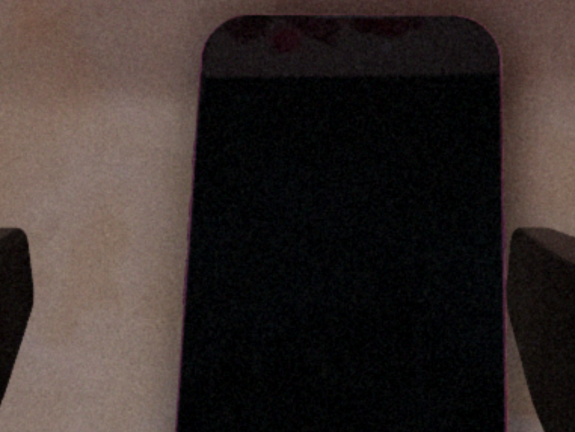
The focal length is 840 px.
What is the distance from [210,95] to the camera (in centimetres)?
19.8

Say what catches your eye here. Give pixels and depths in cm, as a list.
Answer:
- black phone [311,165]: 19.2 cm

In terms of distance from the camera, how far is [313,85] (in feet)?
0.642

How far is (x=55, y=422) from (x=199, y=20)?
4.40 inches

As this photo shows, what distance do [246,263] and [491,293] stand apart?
0.054 m

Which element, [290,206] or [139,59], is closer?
[290,206]

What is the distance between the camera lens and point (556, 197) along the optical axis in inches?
8.32

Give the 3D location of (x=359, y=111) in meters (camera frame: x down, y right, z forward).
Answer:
(-0.024, 0.017, 0.194)

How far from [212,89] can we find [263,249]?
1.59 inches

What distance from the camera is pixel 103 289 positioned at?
0.217m

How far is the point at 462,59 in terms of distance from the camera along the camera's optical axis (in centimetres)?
19.4

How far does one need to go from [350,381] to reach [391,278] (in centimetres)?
2.4

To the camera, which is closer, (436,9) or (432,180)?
(432,180)

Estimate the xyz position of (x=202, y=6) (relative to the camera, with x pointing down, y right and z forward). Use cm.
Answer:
(-5.8, -2.3, 23.0)

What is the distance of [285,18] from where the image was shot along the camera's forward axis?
0.200 metres

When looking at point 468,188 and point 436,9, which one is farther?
point 436,9

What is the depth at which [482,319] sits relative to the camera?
182 mm

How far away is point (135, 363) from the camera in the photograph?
0.699ft
